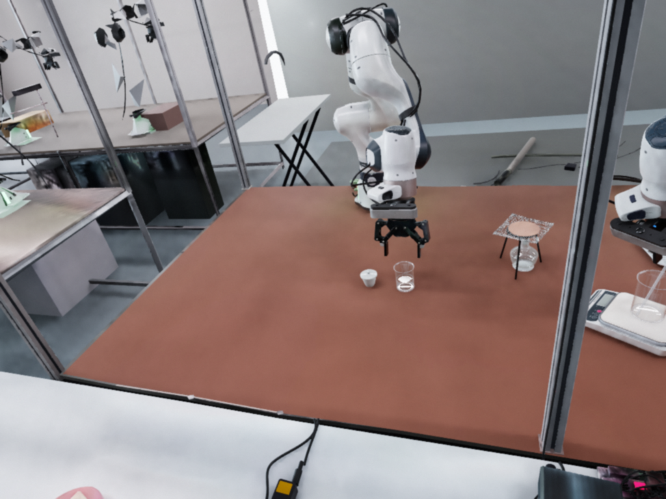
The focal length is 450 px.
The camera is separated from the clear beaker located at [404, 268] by 131.7cm.
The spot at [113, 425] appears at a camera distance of 105.1cm.
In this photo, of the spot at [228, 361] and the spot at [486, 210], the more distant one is the spot at [486, 210].
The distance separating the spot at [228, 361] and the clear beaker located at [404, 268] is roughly 55.5cm.
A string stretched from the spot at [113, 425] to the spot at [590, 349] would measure 111.7cm.
